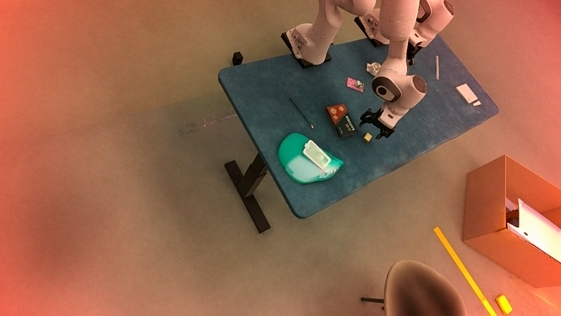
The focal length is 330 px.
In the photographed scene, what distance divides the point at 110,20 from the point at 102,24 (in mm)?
66

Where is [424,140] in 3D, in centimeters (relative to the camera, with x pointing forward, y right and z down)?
(155.8, 68.4, -8.2)

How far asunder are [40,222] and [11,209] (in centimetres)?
14.0

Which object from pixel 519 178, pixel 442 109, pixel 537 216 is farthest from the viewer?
pixel 519 178

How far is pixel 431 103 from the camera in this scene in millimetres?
1697

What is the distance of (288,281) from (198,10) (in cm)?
201.9

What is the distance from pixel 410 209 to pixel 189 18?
2.085 m

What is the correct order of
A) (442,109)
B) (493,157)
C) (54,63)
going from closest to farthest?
(442,109) < (54,63) < (493,157)

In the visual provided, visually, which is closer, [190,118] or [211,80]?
[190,118]

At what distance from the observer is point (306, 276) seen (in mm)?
1829

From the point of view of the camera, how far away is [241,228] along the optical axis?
6.018 ft

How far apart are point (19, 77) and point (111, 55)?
0.495 meters

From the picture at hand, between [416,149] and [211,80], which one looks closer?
[416,149]

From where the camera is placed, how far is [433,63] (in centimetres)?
185.5

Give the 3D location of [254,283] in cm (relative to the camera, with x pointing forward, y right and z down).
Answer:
(172.6, -13.7, 66.2)

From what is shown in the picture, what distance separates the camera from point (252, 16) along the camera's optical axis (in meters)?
2.616

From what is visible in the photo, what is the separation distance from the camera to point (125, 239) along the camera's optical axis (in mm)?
1627

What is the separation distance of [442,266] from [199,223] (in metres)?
1.581

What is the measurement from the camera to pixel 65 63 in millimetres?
1940

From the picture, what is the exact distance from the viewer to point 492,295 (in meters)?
2.160

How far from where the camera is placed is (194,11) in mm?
2446

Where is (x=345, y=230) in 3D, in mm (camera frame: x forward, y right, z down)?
(2035, 407, 448)

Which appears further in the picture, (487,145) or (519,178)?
(487,145)
